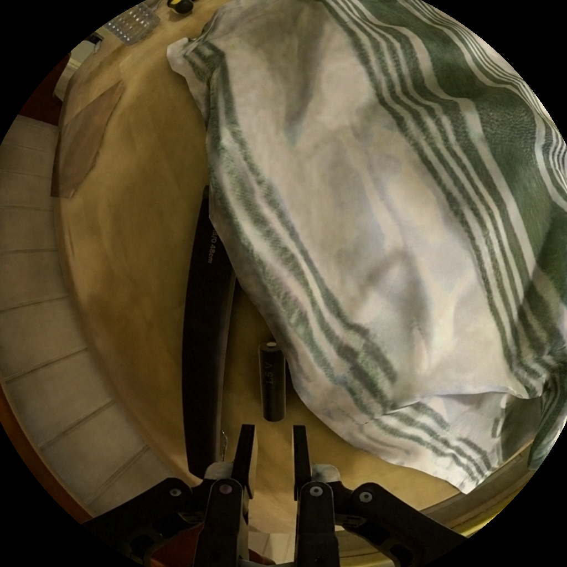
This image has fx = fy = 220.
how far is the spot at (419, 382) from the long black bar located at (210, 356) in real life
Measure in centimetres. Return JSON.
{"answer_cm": 11.3}
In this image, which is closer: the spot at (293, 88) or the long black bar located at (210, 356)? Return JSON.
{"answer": "spot at (293, 88)"}
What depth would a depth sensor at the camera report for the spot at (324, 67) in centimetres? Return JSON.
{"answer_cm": 6.8}
